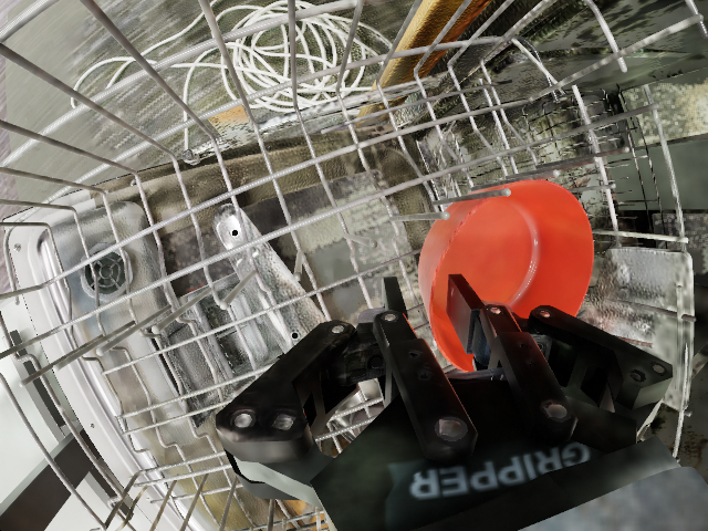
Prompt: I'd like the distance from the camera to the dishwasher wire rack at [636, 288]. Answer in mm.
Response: 206 millimeters

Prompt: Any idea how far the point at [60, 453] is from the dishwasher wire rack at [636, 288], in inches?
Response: 37.3 inches

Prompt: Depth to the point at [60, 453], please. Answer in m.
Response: 0.479 meters

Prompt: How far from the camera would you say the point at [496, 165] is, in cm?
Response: 70.4 centimeters

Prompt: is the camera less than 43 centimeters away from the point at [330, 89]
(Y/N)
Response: N

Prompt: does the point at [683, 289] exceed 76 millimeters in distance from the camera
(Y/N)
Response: Y

